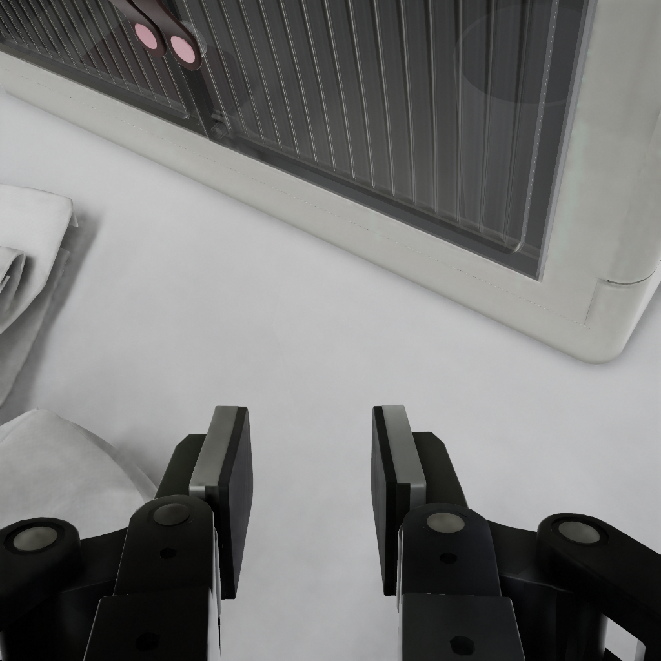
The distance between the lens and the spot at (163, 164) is 0.434 meters.
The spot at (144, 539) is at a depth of 0.094 meters.
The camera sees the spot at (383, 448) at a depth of 0.119 meters.
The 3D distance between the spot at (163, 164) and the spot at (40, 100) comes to 0.117 meters.
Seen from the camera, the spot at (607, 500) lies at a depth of 0.288 meters.
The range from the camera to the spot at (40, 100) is 0.473 meters.
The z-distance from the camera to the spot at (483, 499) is 0.296 meters.
